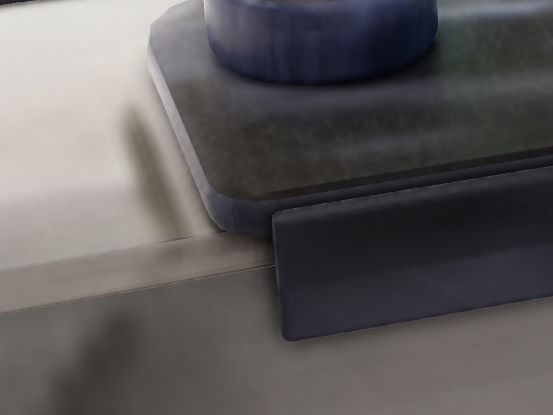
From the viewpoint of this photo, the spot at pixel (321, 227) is 44.5 cm away.
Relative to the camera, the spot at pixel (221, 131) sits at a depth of 47.8 cm.
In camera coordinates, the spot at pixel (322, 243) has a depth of 44.7 cm.
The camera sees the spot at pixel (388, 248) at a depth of 45.1 cm.
